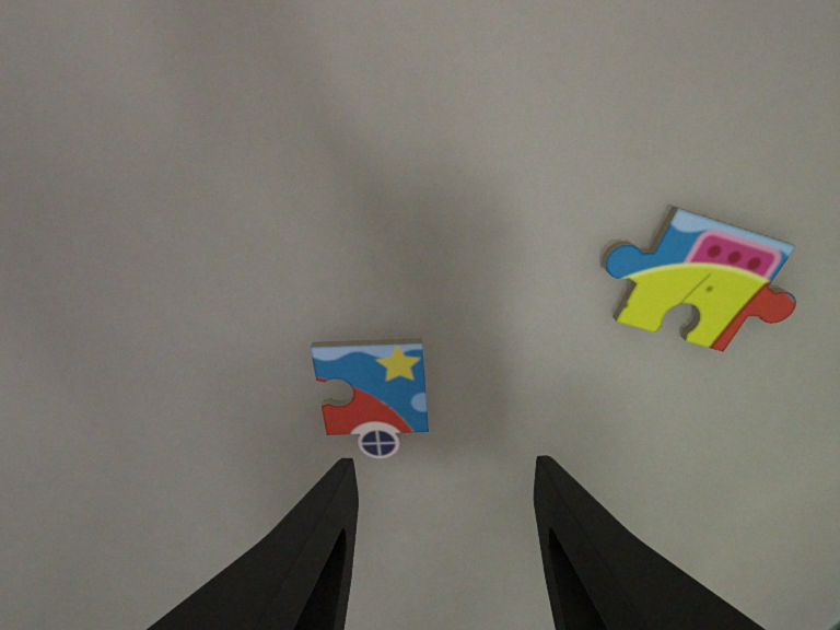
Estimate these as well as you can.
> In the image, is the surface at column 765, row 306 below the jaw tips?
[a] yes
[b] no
[b]
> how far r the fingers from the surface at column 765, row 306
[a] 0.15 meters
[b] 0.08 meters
[b]
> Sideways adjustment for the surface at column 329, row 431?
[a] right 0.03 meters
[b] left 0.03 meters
[b]
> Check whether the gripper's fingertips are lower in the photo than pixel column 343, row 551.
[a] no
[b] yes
[a]
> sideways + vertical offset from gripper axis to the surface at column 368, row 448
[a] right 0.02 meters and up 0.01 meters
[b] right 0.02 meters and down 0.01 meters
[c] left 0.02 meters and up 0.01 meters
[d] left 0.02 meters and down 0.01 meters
[d]
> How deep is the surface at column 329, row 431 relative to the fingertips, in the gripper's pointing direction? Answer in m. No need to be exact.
0.02 meters
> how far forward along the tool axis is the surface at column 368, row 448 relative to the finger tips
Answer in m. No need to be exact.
0.02 meters
